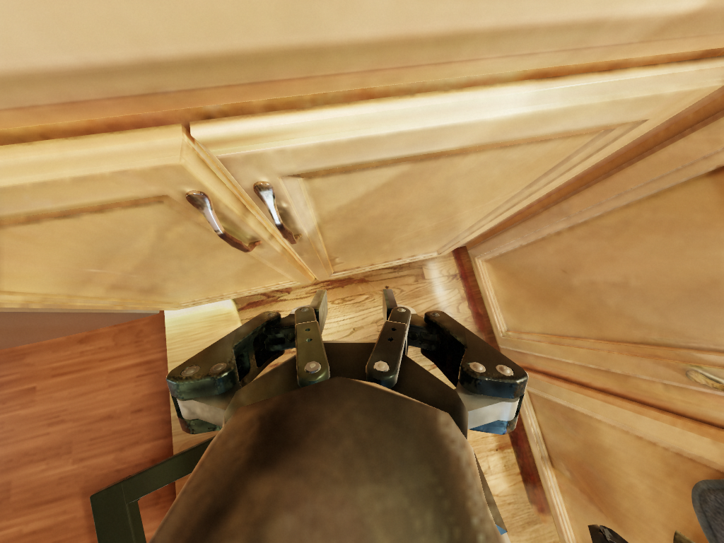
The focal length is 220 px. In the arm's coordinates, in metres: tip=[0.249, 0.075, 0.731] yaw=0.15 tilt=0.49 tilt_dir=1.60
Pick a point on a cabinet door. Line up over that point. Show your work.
Cabinet door: pixel (396, 196)
Spot straight below the gripper: (349, 311)
Offset right in the image: about 0.055 m
Offset up in the image: about 0.133 m
Image right, in the arm's axes = (cos(yaw), sin(yaw)) = (cos(0.15), sin(0.15)) = (0.989, 0.149)
Image up, in the arm's axes = (-sin(yaw), cos(yaw)) = (-0.149, 0.989)
Move = offset right * image right + offset up * image up = 0.055 * (0.989, 0.149) + 0.133 * (-0.149, 0.989) = (0.035, 0.140) m
Target = tip + move = (0.249, 0.075) + (0.035, 0.140) = (0.284, 0.215) m
Length of the move = sqrt(0.035^2 + 0.140^2) = 0.144 m
Lined up before moving (within 0.02 m)? 0.144 >= 0.02, so no
